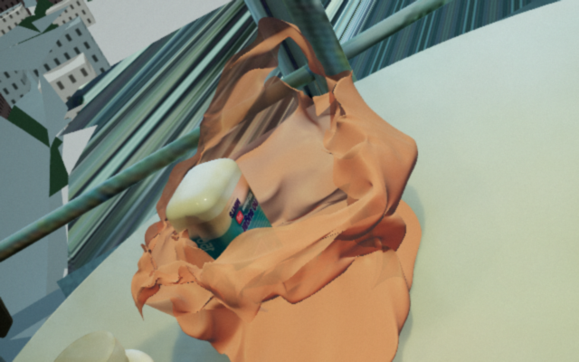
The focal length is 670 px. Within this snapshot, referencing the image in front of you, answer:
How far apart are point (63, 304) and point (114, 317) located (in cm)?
8.4

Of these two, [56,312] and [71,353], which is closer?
[71,353]

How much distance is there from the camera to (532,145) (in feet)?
1.630

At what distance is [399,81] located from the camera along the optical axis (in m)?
0.693

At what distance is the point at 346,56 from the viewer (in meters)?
1.261

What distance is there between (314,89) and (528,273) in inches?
38.57

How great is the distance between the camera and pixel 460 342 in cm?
37.2

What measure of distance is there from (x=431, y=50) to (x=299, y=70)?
21.85 inches

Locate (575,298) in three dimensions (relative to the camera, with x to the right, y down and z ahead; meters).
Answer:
(0.155, 0.063, 0.362)

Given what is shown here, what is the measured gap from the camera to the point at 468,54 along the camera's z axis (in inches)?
26.56

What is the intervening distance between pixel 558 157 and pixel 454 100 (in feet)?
0.507

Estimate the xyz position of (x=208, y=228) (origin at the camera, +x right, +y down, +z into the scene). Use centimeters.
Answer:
(-5.3, 3.1, 43.8)

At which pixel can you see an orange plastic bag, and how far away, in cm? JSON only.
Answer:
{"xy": [318, 170], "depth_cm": 55.5}

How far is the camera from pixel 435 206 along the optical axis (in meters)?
0.486

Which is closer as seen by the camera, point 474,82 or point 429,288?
point 429,288

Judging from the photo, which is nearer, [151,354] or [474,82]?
[151,354]

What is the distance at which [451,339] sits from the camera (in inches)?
14.81

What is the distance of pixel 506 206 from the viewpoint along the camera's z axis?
451mm
